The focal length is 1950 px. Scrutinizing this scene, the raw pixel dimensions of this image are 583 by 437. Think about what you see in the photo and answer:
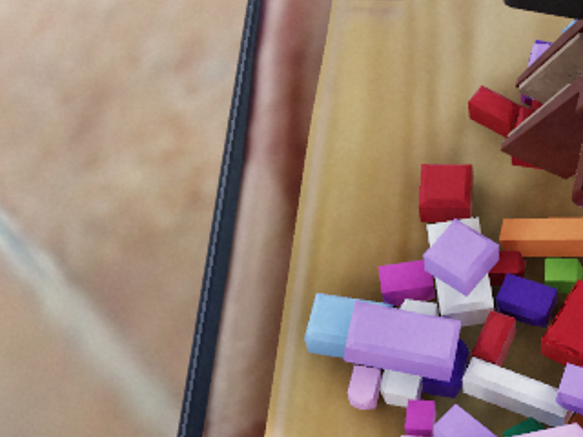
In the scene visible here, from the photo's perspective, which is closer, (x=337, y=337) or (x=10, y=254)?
(x=337, y=337)

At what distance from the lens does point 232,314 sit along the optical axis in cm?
64.0

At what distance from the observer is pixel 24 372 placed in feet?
3.85

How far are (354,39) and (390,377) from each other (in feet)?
0.44

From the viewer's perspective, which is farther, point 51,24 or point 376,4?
point 51,24

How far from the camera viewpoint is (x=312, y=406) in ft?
1.97

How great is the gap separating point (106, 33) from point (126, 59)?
1.04 inches

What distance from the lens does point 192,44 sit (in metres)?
1.28

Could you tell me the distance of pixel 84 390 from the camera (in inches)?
45.71

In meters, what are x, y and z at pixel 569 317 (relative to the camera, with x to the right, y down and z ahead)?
(0.083, 0.030, 0.591)

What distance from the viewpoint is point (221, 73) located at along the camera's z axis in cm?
126.6

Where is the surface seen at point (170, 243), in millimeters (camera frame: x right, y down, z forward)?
(-75, 15, 1206)

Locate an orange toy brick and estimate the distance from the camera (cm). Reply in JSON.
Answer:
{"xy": [563, 237], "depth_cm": 60.0}

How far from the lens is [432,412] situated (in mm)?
585

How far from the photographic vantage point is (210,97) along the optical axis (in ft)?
4.13

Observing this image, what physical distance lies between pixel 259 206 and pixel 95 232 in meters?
0.57

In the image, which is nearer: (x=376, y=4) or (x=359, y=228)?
(x=359, y=228)

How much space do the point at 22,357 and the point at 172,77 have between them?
0.712ft

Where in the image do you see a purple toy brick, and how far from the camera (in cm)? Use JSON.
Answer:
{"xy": [429, 352], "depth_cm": 58.2}
